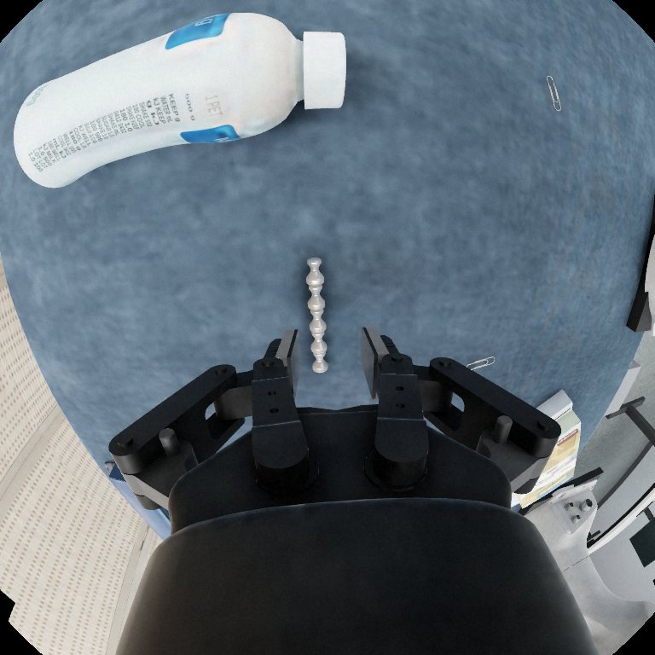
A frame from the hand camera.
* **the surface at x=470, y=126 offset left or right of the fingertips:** Right: 88 millimeters
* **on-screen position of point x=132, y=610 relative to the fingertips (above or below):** Below
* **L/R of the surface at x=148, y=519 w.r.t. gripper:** Left
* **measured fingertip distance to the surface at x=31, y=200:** 263 millimeters
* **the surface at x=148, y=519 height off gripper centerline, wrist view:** Down: 221 millimeters
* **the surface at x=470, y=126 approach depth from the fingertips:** 33 millimeters
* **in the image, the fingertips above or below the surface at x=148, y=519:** Above
